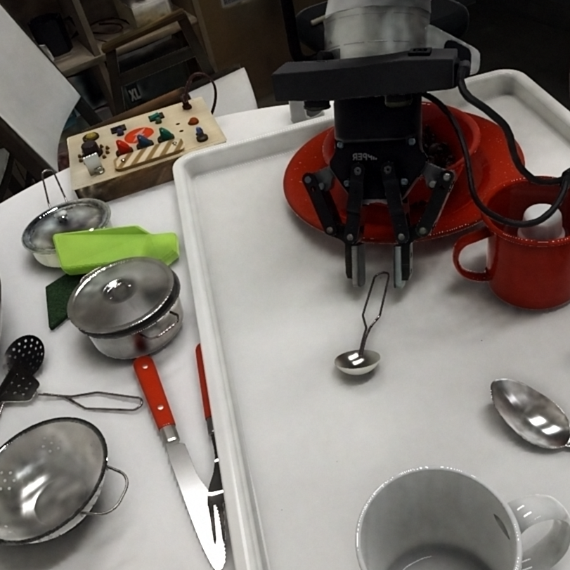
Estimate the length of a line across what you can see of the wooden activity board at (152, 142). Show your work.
Actual size ≈ 21.2 cm
Edge pixels: (71, 184), (214, 111)
Size in pixels = √((214 - 71)² + (184 - 111)²) = 161 px
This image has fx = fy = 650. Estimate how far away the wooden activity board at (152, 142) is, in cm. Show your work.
Depth = focal length × actual size / size in pixels = 650 × 21.2 / 161 = 85.6 cm
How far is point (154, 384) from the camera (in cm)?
54.8
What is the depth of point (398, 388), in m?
0.511
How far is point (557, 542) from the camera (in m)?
0.370
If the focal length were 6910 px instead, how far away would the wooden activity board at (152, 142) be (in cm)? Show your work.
Depth = focal length × actual size / size in pixels = 6910 × 21.2 / 161 = 909.9 cm
